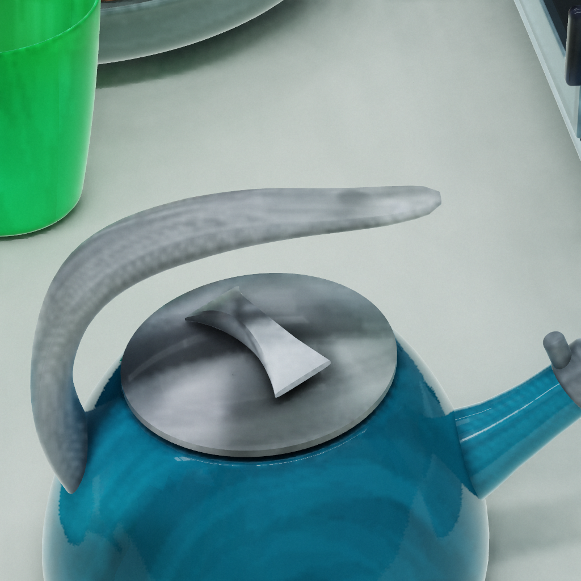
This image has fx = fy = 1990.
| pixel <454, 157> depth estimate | 72cm |
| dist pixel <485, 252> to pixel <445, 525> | 19cm |
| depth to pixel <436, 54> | 78cm |
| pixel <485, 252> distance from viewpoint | 67cm |
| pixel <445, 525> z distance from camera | 50cm |
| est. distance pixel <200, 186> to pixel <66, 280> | 24cm |
